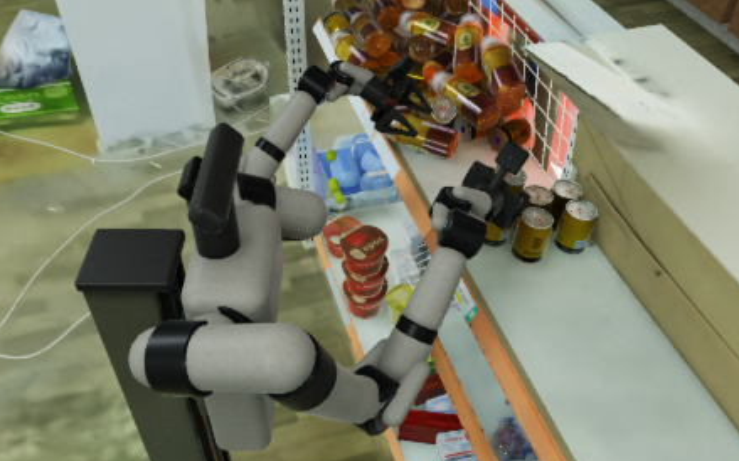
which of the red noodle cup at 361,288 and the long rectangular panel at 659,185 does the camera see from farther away In this photo, of the red noodle cup at 361,288 and the long rectangular panel at 659,185, the more distant one is the red noodle cup.
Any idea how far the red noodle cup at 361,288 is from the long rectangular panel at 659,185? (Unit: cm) The distance separating the red noodle cup at 361,288 and the long rectangular panel at 659,185 is roughly 129 centimeters.
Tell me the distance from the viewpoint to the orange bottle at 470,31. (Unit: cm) Seen from the camera, the orange bottle at 470,31 lies at a depth of 170 centimeters.
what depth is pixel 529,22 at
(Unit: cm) In camera coordinates, pixel 529,22 has a depth of 143 centimeters.
